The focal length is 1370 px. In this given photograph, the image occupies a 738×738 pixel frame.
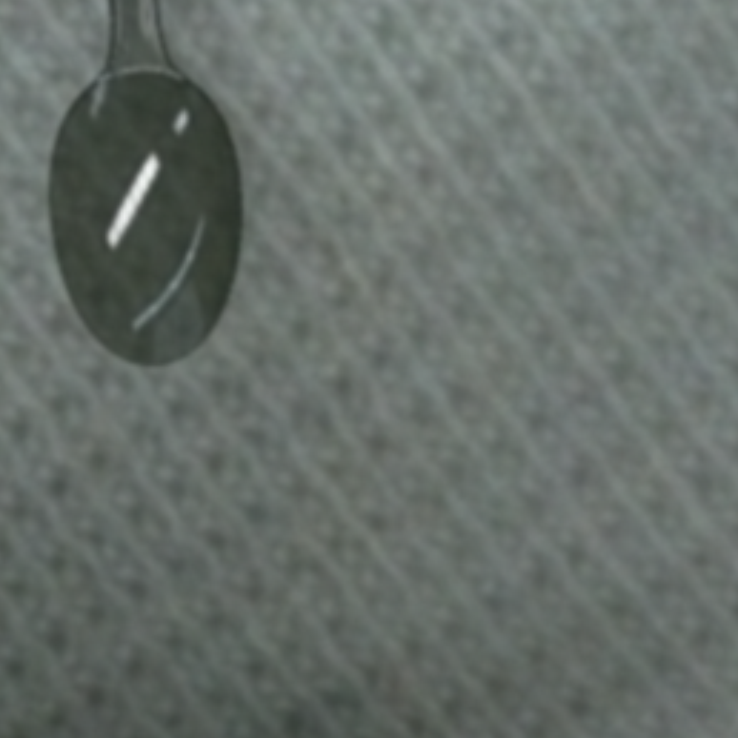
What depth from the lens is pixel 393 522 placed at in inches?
9.00

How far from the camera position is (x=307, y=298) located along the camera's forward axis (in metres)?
0.223

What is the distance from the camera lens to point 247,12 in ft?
0.704

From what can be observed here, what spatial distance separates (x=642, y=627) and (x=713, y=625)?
12mm

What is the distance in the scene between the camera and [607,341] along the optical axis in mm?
221

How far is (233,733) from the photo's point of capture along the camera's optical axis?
23.7 cm

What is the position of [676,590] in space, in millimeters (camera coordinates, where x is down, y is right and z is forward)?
(36, 50, 228)

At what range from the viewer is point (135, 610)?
0.234 m

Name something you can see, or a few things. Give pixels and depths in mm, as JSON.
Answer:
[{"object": "spoon", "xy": [173, 144], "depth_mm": 216}]

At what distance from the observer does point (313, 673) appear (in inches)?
9.22

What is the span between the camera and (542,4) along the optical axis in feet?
0.695

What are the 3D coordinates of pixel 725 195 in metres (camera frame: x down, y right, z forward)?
(-0.028, 0.057, 0.216)
